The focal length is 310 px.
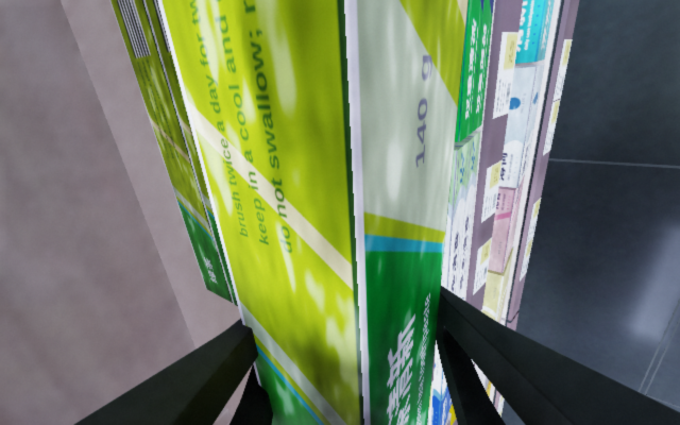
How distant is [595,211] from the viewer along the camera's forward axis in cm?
68.6

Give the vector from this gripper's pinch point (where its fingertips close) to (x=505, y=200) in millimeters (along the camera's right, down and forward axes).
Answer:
(256, -53, 375)

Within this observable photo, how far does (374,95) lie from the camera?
43 millimetres

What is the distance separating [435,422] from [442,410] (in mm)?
24

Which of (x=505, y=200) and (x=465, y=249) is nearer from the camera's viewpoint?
(x=465, y=249)

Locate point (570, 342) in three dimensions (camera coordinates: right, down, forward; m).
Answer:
(0.622, 0.352, 0.833)

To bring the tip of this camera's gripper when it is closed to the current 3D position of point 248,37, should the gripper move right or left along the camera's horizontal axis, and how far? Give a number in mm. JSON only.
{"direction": "left", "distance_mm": 19}

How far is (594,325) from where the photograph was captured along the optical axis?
0.78 m

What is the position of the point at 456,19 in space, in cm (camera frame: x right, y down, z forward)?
(2.4, -3.9, 6.2)

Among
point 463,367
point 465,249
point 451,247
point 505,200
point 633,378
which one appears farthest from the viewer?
point 633,378

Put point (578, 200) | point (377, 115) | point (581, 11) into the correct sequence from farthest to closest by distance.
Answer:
point (578, 200), point (581, 11), point (377, 115)

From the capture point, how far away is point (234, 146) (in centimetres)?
5.6

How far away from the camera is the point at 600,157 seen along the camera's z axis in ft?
2.11

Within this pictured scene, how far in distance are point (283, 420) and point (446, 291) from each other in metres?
0.07

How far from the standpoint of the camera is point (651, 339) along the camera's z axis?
719 millimetres

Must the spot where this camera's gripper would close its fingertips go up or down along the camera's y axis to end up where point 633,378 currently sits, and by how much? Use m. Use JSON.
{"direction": "down", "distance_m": 0.385}

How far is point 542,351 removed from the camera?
6.3 cm

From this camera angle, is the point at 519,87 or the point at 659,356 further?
the point at 659,356

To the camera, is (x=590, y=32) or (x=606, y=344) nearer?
(x=590, y=32)

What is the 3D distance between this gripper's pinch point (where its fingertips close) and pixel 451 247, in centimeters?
24.0

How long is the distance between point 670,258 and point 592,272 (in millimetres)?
136

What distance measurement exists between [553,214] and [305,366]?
0.84 meters

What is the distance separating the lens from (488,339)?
0.07 meters

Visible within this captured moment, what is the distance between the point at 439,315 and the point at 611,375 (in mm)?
1048

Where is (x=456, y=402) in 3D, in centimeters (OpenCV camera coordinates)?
(3.5, 5.7, 9.2)

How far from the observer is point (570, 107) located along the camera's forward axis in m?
0.64

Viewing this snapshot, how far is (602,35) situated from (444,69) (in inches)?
29.74
